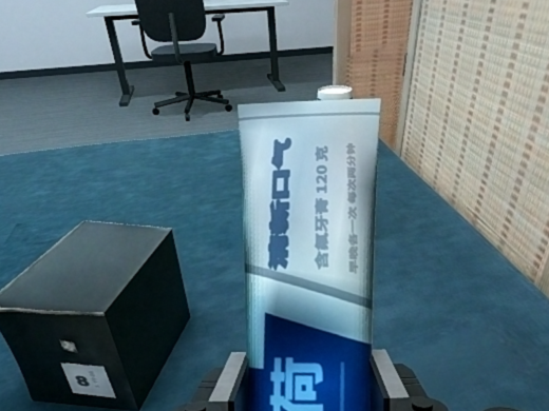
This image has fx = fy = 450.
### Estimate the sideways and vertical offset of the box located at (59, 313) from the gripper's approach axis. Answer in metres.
Left: 0.159 m / down: 0.017 m.

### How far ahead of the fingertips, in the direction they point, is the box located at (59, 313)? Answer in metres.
0.138 m.

